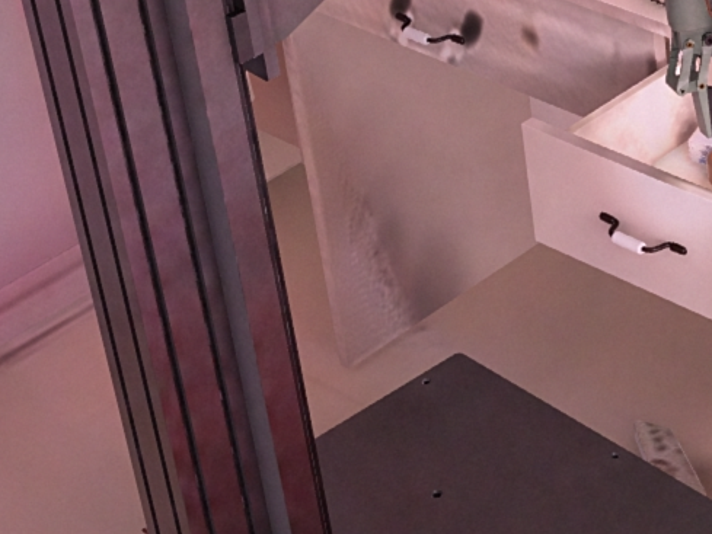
A string stretched from the spot at (682, 301) to the spot at (83, 172) would measure 68 cm.
A string stretched from the spot at (283, 444) to the spot at (166, 438) would measure 11 cm.
A string stretched from the spot at (190, 299) to the spot at (535, 483) would measure 61 cm.
The depth of the spot at (682, 301) is 248 cm.
The spot at (83, 172) lies at roughly 206 cm from the camera.
The camera depth at the spot at (535, 483) is 261 cm.
